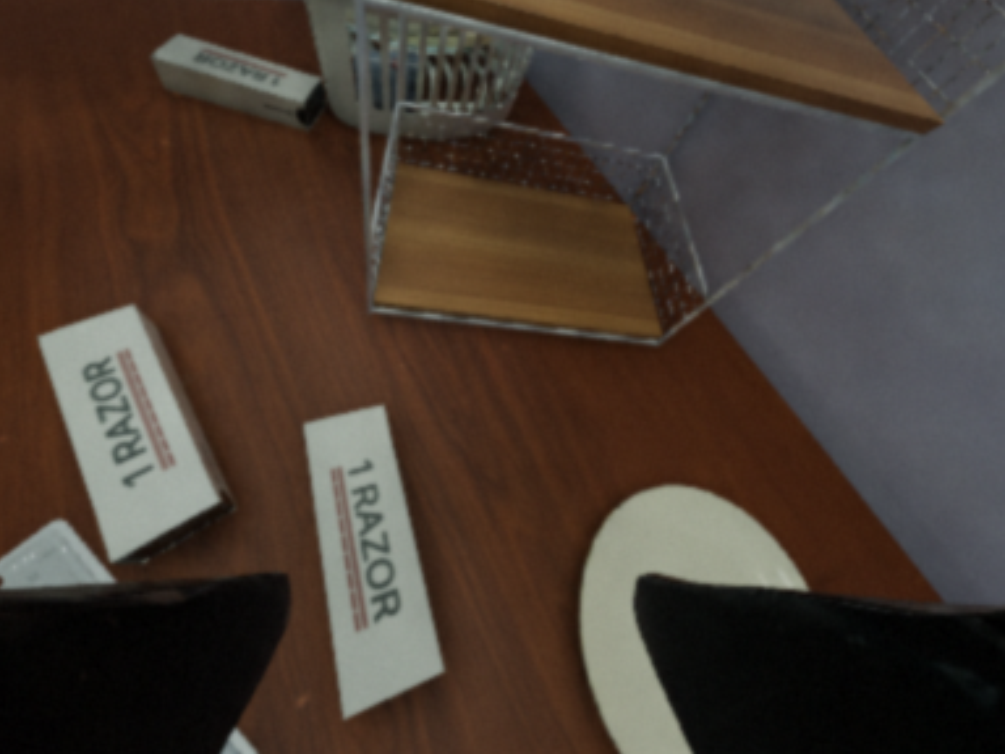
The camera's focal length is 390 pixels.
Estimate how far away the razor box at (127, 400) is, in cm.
27.1
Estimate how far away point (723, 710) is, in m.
0.063
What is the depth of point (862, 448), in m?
0.369
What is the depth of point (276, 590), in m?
0.090
